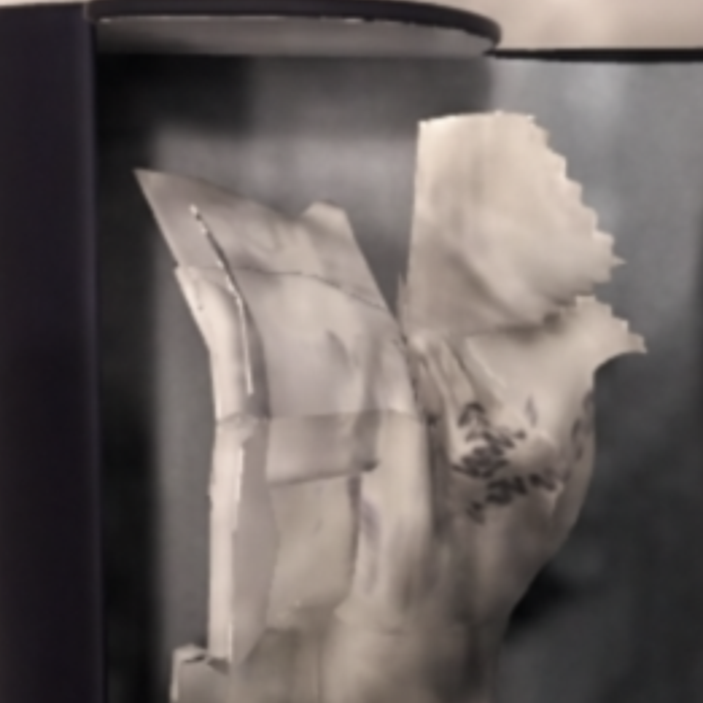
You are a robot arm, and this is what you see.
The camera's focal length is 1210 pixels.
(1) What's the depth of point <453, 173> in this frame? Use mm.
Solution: about 106 millimeters
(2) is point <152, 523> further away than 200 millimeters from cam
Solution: nope
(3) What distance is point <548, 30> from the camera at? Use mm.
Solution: about 138 millimeters
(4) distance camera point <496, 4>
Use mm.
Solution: about 137 millimeters
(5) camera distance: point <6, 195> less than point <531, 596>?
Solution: yep
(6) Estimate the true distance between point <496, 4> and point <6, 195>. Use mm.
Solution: about 59 millimeters
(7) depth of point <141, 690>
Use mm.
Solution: about 147 millimeters
